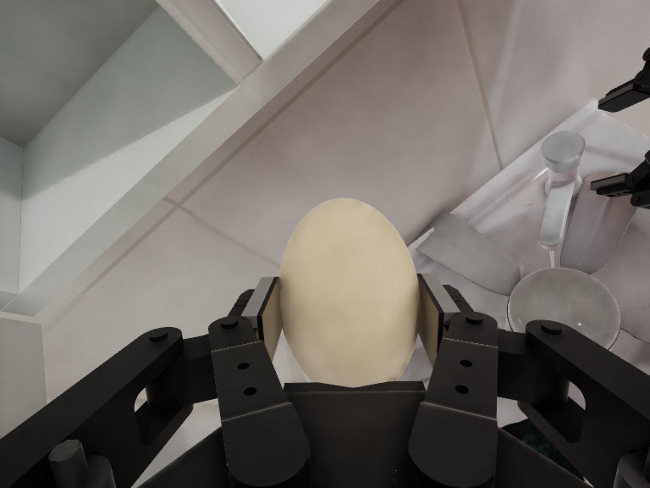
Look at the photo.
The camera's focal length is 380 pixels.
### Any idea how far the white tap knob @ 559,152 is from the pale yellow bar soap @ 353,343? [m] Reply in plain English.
The distance separating the white tap knob @ 559,152 and the pale yellow bar soap @ 353,343 is roughly 0.376 meters.

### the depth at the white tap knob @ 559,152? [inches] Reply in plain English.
Along the camera's viewing axis, the white tap knob @ 559,152 is 15.7 inches out.

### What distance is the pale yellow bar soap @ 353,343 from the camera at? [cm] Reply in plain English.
In camera coordinates, the pale yellow bar soap @ 353,343 has a depth of 13.4 centimeters.

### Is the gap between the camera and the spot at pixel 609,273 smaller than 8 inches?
No.

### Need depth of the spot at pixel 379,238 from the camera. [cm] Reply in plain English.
In camera coordinates, the spot at pixel 379,238 has a depth of 14.3 centimeters.

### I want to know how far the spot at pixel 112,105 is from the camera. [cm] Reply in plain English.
The distance between the lens and the spot at pixel 112,105 is 19.3 centimeters.

